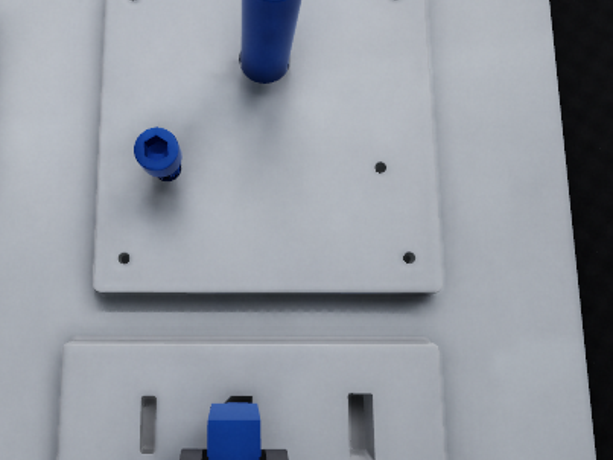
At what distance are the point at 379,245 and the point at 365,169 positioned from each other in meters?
0.025

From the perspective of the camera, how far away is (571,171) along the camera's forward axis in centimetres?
17.6

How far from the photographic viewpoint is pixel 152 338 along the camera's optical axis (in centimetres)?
13.7

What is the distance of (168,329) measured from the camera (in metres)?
0.139

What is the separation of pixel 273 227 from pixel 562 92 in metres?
0.121

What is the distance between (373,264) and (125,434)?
0.092m

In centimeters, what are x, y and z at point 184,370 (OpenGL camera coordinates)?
(-3.8, -4.3, -13.0)

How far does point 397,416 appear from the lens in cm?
13.9

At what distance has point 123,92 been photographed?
0.456 feet

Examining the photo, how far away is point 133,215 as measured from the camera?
0.134m

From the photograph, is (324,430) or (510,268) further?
(510,268)

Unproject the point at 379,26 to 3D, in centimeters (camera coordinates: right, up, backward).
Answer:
(2.3, 6.9, -15.6)

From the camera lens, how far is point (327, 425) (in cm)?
13.5

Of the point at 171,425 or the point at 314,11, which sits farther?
the point at 314,11

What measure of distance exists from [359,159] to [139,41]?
8.4cm

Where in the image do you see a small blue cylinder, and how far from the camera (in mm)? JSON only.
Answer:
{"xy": [154, 146], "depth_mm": 124}

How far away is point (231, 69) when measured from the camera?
0.479ft
